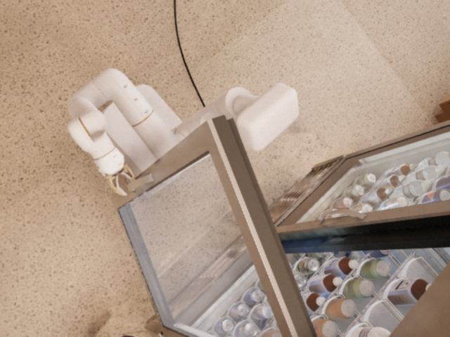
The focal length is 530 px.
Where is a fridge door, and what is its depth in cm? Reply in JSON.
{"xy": [188, 215], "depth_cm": 149.5}
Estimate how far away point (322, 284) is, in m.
1.936
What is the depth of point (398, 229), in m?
1.778
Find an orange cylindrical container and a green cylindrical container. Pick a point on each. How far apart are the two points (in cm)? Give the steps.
Orange cylindrical container: at (346, 312), depth ≈ 169.6 cm
Green cylindrical container: at (377, 272), depth ≈ 176.0 cm
Gap across the image ≈ 16.5 cm
Depth gap = 176.0 - 169.6 = 6.4 cm
Distance = √(gap across the image² + depth gap²) = √(16.5² + 6.4²) = 17.7 cm
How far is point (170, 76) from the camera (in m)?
3.143
